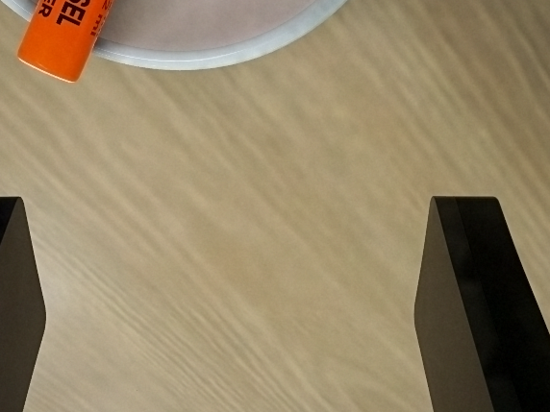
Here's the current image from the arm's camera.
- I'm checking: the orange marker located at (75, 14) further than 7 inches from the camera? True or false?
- True.
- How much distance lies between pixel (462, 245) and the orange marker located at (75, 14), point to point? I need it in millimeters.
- Looks like 153 millimeters.
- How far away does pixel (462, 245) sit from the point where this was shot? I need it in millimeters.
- The camera is 87 millimeters from pixel (462, 245).
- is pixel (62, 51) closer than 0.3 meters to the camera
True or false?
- True.
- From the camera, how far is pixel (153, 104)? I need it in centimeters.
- Its depth is about 31.5 centimeters.
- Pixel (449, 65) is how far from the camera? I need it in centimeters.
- Close to 29.1 centimeters.
